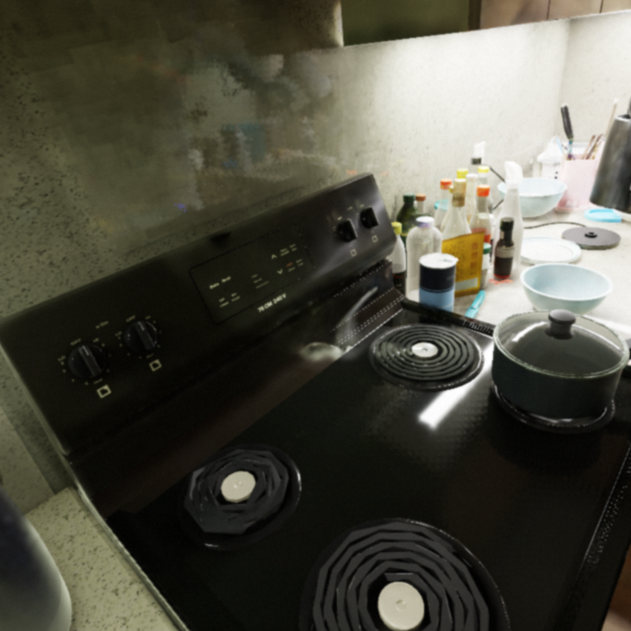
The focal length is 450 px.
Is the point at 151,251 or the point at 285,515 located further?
the point at 151,251

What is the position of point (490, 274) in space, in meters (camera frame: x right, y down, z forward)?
(0.484, -0.113, 1.238)

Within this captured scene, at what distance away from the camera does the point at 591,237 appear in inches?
52.68

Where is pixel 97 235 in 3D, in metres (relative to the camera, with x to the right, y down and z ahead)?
(-0.326, -0.119, 0.669)

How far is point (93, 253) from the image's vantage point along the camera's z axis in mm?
672

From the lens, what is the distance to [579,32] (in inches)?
68.24

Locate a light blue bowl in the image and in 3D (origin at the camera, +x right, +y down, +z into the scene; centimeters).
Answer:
(570,284), at (60.8, -7.5, 107.2)

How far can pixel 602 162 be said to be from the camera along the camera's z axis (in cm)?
121.7

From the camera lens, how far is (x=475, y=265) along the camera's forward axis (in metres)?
1.110

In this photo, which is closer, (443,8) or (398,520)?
(398,520)

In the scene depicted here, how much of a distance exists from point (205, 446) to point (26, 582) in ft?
0.945

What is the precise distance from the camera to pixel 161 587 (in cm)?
53.4

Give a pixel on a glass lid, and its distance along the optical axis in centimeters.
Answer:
(556, 359), 66.0 centimeters

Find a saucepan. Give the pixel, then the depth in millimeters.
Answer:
(534, 392), 675 millimeters

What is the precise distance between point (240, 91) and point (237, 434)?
1.933ft

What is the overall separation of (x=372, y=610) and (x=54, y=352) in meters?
0.498

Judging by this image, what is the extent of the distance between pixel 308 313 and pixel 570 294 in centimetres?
64.9

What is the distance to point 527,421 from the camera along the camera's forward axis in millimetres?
704

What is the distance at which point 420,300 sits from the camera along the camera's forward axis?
1.074m

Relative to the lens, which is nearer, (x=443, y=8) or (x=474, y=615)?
(x=474, y=615)
